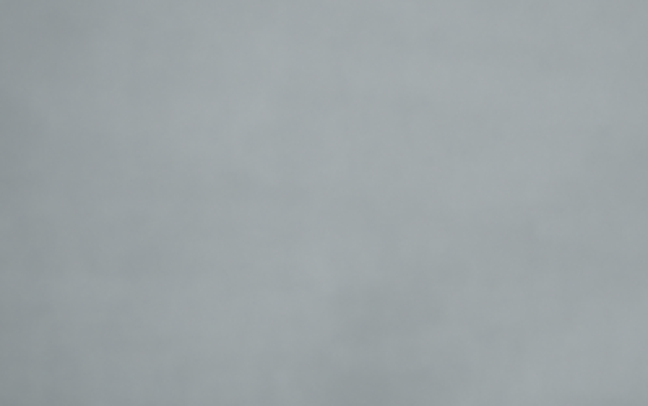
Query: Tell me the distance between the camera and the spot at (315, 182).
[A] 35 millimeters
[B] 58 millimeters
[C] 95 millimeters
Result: [C]
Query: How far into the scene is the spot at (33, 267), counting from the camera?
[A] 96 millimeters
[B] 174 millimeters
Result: [A]
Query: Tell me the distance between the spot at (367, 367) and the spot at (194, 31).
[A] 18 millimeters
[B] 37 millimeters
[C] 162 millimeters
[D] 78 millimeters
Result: [B]
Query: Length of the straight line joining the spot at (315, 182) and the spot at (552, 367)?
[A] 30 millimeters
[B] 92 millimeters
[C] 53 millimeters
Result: [A]
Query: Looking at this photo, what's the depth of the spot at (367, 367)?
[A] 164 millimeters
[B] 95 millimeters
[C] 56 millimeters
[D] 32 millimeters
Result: [B]
